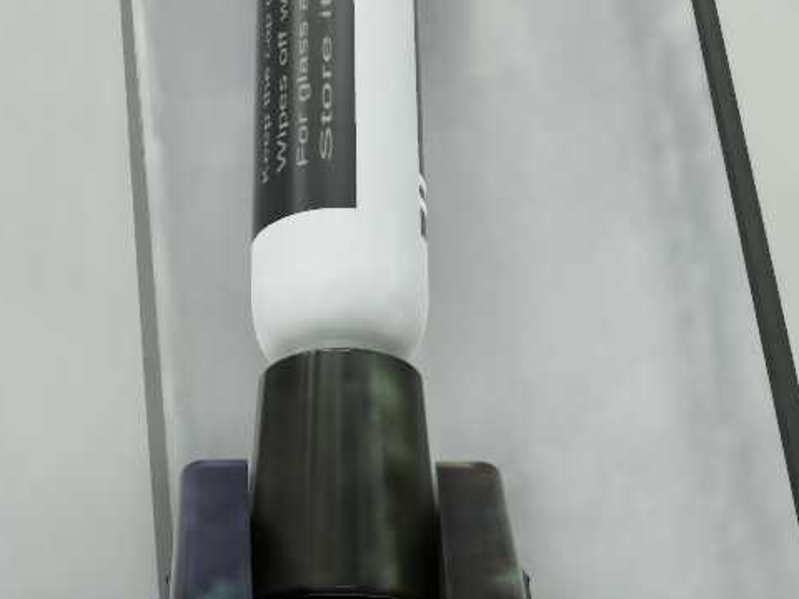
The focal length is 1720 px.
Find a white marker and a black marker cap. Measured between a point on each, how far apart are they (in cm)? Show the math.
White marker: pixel (322, 213), depth: about 16.0 cm
Black marker cap: pixel (322, 463), depth: about 14.9 cm
Difference in the image plane: about 2.2 cm
Depth difference = 16.0 - 14.9 = 1.1 cm
Total distance = sqrt(difference in the image plane^2 + depth difference^2) = sqrt(2.2^2 + 1.1^2) = 2.5 cm
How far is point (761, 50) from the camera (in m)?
0.47
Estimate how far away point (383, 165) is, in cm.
16.4
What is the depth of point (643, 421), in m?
0.18
